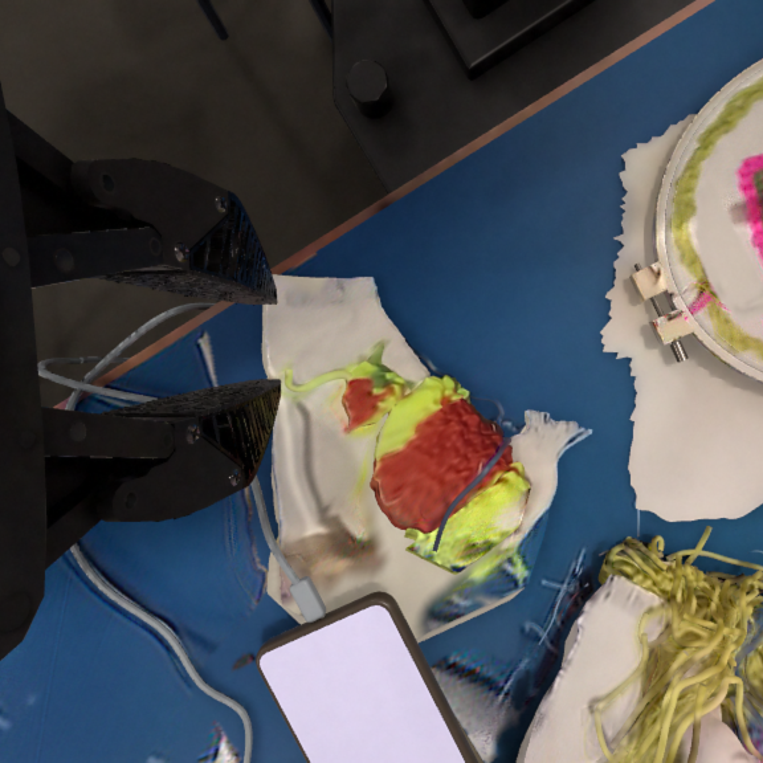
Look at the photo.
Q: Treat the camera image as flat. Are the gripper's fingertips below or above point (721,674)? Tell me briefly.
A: The gripper's fingertips appear above point (721,674) in the camera image.
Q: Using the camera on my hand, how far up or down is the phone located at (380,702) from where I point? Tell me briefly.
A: Should be 0.168 m down.
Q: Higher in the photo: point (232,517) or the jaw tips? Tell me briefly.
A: The jaw tips are higher in the photo.
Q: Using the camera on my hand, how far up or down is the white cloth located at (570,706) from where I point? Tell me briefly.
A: Should be 0.168 m down.
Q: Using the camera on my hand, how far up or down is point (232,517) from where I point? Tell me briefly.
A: Should be 0.094 m down.
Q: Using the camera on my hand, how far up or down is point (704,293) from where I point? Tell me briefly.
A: Should be 0.022 m up.
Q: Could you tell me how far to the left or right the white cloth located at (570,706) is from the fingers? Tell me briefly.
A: Maybe 0.122 m to the right.
